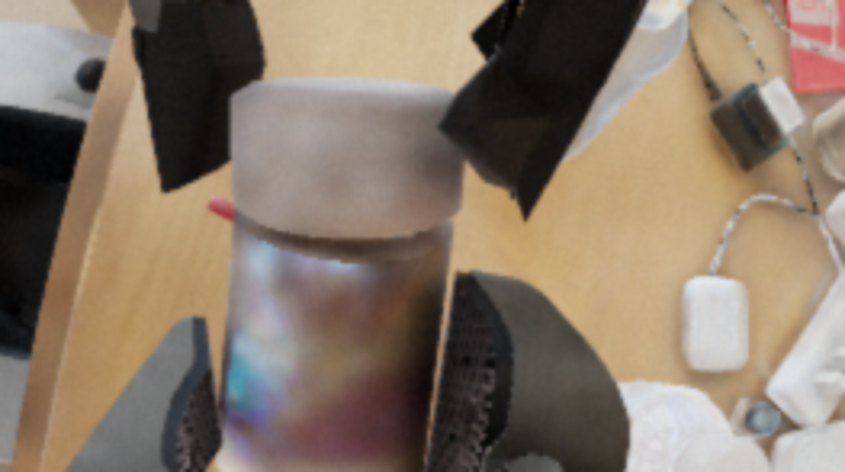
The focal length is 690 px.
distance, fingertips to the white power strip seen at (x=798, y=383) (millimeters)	374
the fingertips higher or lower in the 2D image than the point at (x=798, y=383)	higher
